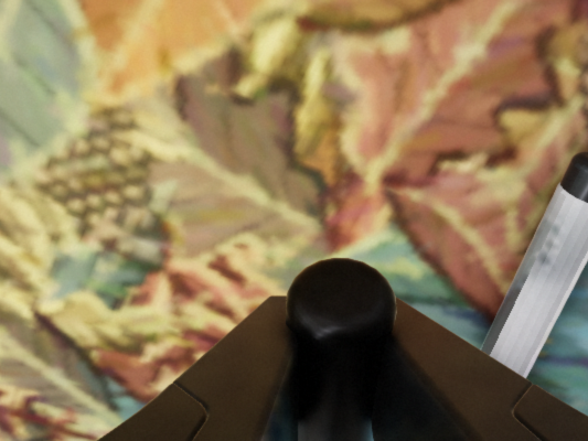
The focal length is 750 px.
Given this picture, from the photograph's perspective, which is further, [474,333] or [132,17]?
[474,333]

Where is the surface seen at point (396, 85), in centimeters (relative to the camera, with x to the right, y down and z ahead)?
(2.4, -3.1, 17.5)

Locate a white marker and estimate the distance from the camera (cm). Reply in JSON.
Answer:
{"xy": [581, 185], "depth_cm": 17.8}

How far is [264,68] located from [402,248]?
0.060 meters

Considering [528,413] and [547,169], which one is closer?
[528,413]

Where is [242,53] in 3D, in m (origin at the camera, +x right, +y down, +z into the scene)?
(-0.012, -0.038, 0.170)

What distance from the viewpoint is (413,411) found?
8.1 centimetres

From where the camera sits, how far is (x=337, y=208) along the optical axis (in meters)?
0.191

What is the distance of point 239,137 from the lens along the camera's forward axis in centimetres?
18.0

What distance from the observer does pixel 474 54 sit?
172mm

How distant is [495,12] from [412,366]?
111 millimetres

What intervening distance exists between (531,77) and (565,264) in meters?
0.047

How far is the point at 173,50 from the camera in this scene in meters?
0.169

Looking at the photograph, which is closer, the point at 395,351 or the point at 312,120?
the point at 395,351

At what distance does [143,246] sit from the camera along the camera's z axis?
194 mm

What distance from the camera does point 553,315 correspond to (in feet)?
0.635

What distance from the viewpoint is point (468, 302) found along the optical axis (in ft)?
0.679

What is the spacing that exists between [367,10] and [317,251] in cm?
6.4
